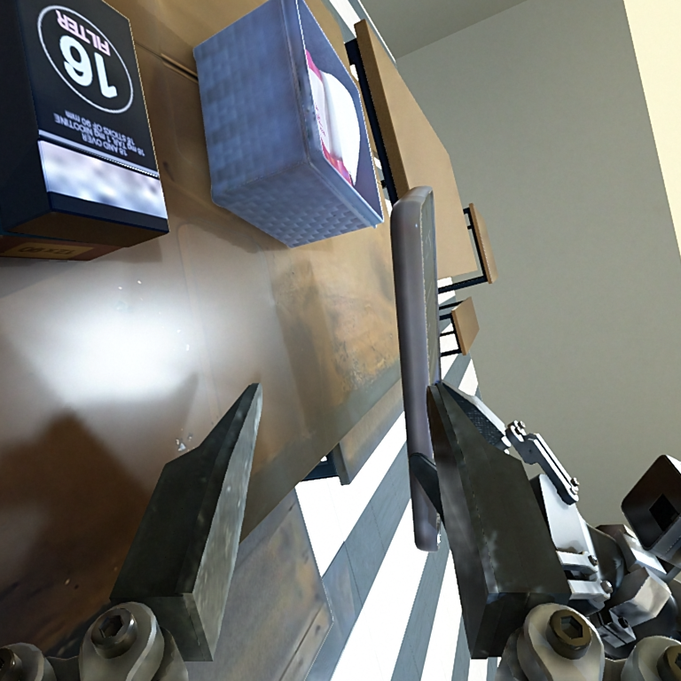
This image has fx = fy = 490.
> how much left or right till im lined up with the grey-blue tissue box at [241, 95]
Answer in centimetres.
7.2 cm left
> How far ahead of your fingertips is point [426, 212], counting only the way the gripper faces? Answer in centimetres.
about 11.7 cm
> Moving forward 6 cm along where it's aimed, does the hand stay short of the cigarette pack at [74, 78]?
yes
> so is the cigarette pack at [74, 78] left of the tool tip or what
yes
